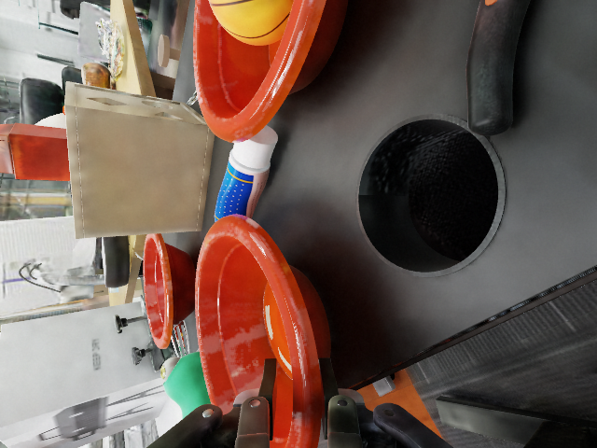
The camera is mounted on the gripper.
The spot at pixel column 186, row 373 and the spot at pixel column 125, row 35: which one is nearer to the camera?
The spot at pixel column 186, row 373, I think.

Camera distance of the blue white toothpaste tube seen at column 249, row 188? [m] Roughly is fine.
Maybe 0.25 m.

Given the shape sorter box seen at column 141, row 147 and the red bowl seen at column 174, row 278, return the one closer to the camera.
the shape sorter box

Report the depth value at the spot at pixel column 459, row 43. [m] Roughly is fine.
Close to 0.13 m.

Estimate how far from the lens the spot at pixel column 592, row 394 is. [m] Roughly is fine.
It's roughly 0.64 m from the lens.

